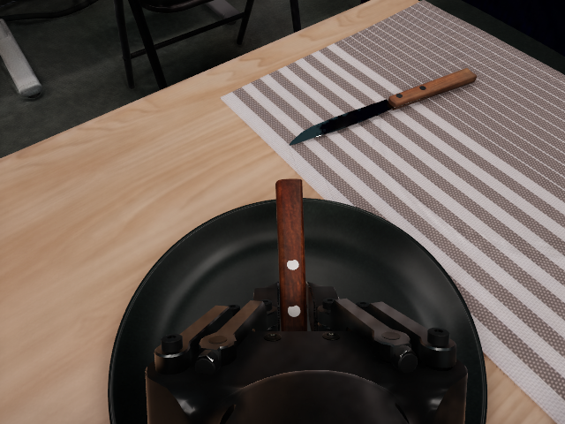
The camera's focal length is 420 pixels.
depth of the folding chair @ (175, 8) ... 90.3cm
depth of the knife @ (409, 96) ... 39.7cm
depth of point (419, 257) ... 27.8cm
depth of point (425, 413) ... 10.7cm
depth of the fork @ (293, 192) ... 25.7cm
